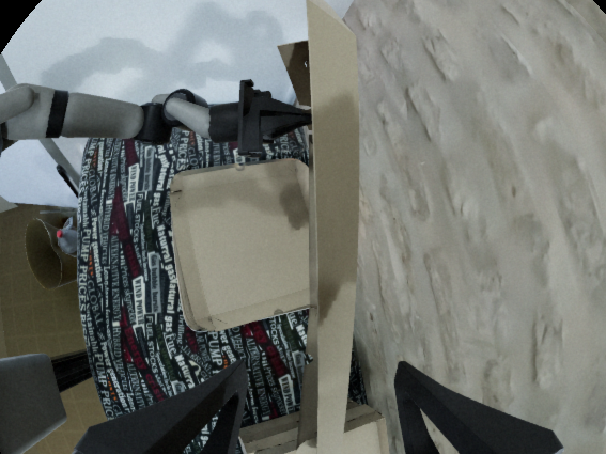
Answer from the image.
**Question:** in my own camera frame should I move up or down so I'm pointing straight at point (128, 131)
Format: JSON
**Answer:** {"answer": "up"}

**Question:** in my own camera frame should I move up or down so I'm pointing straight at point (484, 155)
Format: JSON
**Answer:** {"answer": "up"}

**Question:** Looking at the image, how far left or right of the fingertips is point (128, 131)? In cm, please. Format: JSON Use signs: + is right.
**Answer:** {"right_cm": -26.8}

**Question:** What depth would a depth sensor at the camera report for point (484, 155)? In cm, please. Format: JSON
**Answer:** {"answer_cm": 30.7}

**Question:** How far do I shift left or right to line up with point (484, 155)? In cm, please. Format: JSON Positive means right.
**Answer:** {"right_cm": 24.2}

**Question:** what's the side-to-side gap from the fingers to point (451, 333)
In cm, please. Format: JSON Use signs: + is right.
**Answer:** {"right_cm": 24.0}

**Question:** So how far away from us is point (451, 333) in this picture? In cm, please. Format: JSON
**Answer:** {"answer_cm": 41.4}

